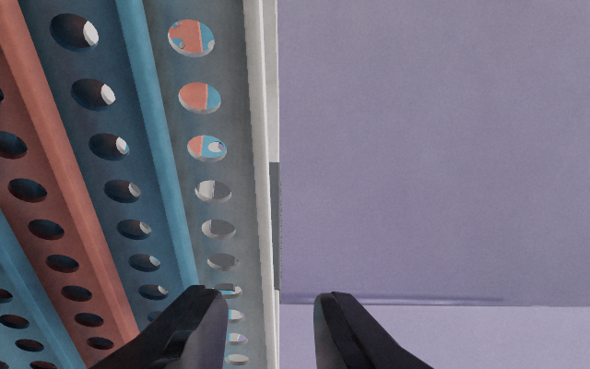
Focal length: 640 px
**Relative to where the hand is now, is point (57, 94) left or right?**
Left

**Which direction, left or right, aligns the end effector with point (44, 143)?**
Left

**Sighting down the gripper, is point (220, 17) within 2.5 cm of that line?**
Nope

